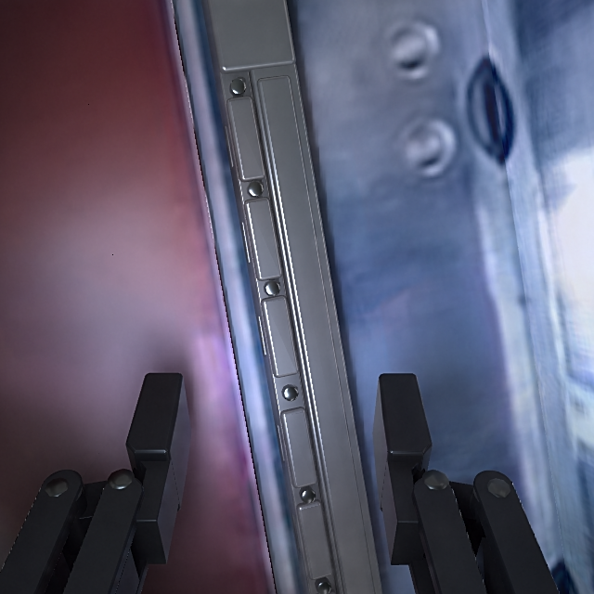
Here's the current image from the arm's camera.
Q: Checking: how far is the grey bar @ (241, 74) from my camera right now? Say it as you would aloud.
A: fifteen centimetres
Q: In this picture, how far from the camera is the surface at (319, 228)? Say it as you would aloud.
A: fifteen centimetres
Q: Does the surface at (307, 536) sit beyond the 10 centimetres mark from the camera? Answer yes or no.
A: yes
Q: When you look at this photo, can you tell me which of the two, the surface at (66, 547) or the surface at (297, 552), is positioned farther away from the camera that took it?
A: the surface at (297, 552)
